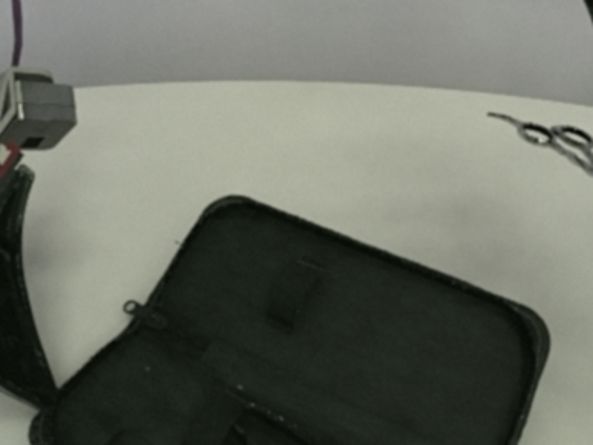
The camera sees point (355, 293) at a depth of 10.6 inches.
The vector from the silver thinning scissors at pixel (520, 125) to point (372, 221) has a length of 5.5 inches.
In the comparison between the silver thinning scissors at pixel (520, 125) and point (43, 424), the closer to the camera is point (43, 424).
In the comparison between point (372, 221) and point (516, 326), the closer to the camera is point (516, 326).
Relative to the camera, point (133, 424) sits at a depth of 8.9 inches.
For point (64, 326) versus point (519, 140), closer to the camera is point (64, 326).
